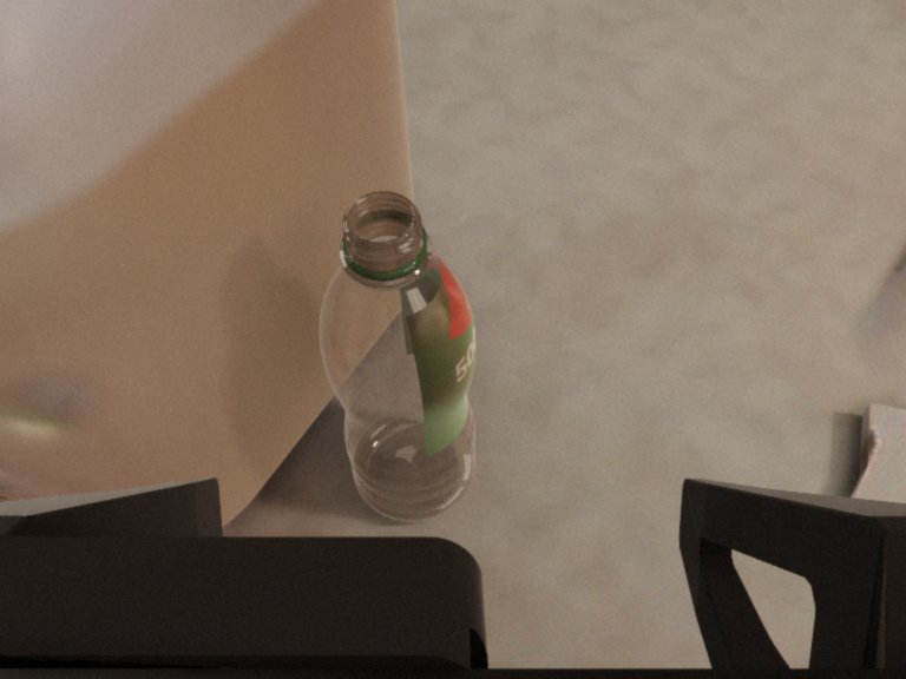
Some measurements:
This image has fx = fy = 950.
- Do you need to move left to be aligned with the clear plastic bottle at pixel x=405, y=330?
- yes
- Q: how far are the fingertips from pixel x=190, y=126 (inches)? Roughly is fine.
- 7 in
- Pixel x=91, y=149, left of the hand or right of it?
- left
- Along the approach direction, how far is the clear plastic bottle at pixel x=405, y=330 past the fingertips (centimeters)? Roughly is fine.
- 16 cm
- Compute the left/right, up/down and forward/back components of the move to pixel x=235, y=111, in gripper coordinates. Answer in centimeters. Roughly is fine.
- 7 cm left, then 7 cm up, then 17 cm forward
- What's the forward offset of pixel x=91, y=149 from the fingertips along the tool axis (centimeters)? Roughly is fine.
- 11 cm
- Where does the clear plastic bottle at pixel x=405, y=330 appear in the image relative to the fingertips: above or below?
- above
